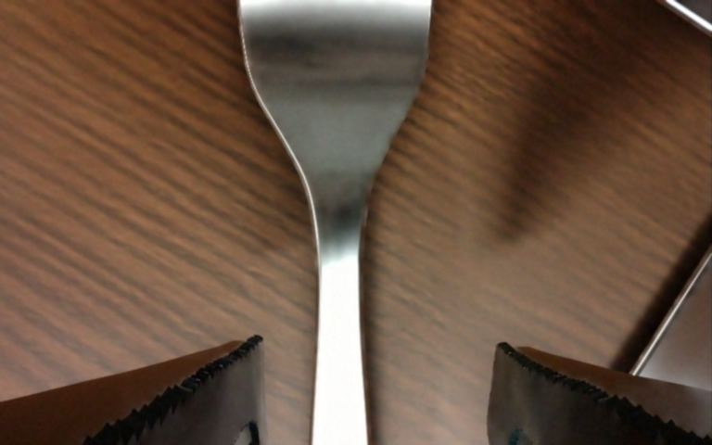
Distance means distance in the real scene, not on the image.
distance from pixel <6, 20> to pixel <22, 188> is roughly 1.0 inches
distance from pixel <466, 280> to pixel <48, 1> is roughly 2.9 inches
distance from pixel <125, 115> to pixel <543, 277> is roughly 2.7 inches
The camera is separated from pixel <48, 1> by 4.3 inches.
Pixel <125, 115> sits 4.5 inches from the camera.
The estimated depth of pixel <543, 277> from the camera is 4.8 inches.
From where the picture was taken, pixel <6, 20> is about 4.3 inches away.
